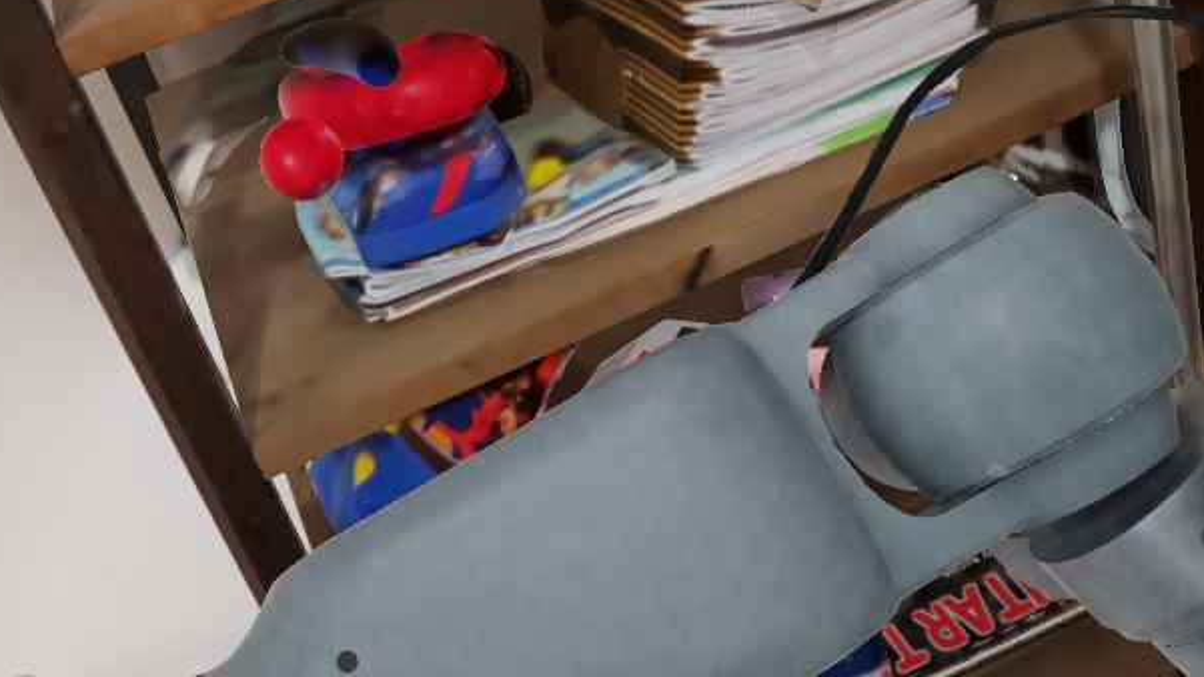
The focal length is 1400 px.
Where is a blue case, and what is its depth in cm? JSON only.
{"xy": [433, 185], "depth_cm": 64.1}
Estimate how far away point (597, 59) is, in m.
0.715
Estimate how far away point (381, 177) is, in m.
0.661
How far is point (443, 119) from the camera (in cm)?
67.9
